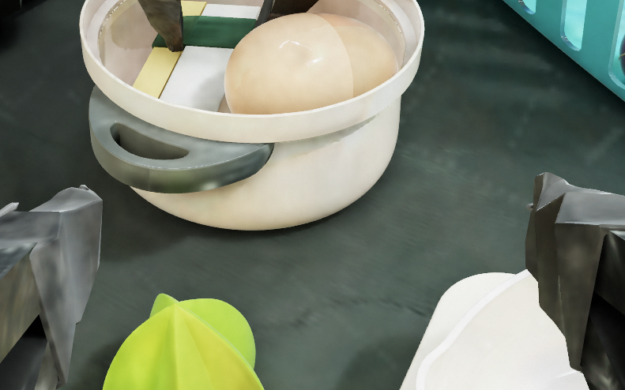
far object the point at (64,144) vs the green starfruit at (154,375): point at (64,144)
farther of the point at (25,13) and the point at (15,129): point at (25,13)
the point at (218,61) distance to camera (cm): 31.7
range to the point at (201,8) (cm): 34.8
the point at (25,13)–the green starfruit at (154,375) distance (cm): 22.9
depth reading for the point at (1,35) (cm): 39.1
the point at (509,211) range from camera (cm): 32.8
